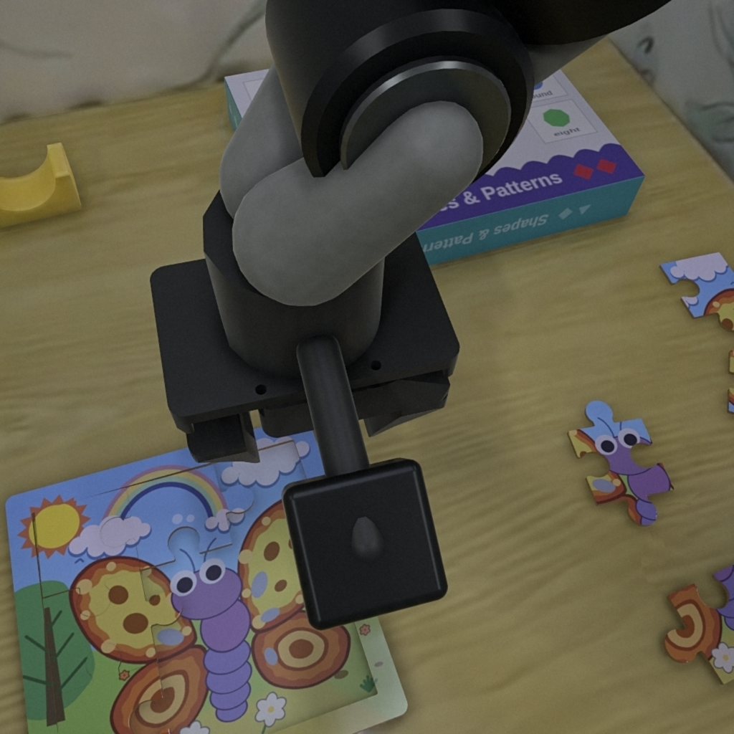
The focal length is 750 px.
Seen from the camera, of pixel (630, 463) and pixel (334, 730) the further one is pixel (630, 463).
Looking at pixel (280, 719) and pixel (461, 247), the one further back is pixel (461, 247).
Looking through the camera, pixel (547, 130) is about 0.478m away.
Of pixel (421, 476) and pixel (261, 450), the camera is closer to pixel (421, 476).
Pixel (261, 450) and pixel (280, 719) sit about 0.125m from each other.
The real-world distance between pixel (630, 463) and pixel (421, 476) is approximately 0.208m.
